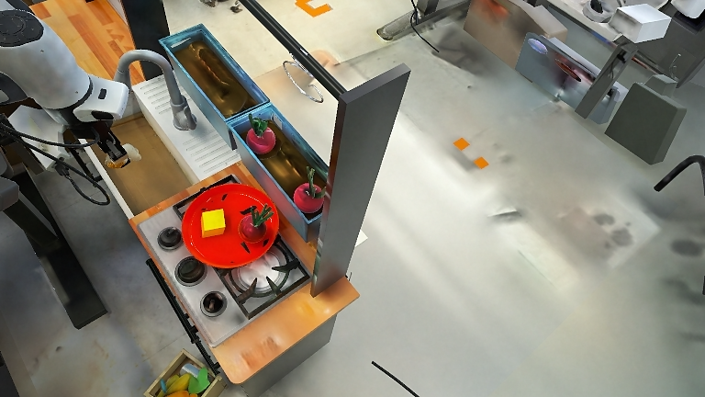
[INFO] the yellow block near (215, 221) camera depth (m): 0.877
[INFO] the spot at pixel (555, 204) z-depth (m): 1.768
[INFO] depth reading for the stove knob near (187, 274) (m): 0.852
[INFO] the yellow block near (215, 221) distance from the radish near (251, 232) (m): 0.078
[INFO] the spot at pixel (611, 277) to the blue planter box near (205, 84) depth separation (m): 0.679
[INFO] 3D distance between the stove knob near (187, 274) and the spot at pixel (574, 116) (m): 1.811
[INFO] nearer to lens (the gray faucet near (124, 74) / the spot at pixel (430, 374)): gray faucet near (124, 74)
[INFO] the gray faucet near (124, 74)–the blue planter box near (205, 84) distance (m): 0.150
